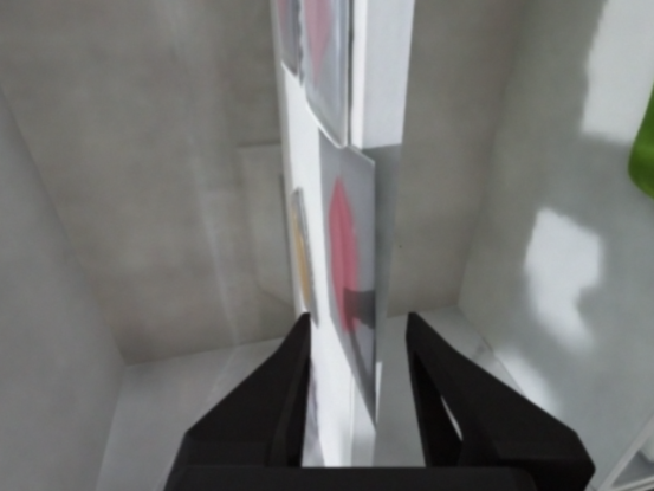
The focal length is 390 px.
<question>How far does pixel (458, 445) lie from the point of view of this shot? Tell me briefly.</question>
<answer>The camera sees pixel (458, 445) at a depth of 12.7 cm.</answer>
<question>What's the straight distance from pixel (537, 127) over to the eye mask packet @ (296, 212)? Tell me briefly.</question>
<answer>A straight line from pixel (537, 127) to the eye mask packet @ (296, 212) would be 26.6 cm long.</answer>
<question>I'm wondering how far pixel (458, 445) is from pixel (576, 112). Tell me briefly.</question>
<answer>The actual distance between pixel (576, 112) and pixel (458, 445) is close to 33.4 cm.</answer>
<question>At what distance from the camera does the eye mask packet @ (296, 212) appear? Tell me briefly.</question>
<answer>The distance between the lens and the eye mask packet @ (296, 212) is 31.7 cm.</answer>
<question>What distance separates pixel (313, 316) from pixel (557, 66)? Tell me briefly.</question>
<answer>Taking depth into account, pixel (313, 316) and pixel (557, 66) are 31.8 cm apart.</answer>
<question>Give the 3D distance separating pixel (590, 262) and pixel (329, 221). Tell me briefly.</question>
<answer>The Euclidean distance from pixel (590, 262) to pixel (329, 221) measures 29.5 cm.</answer>
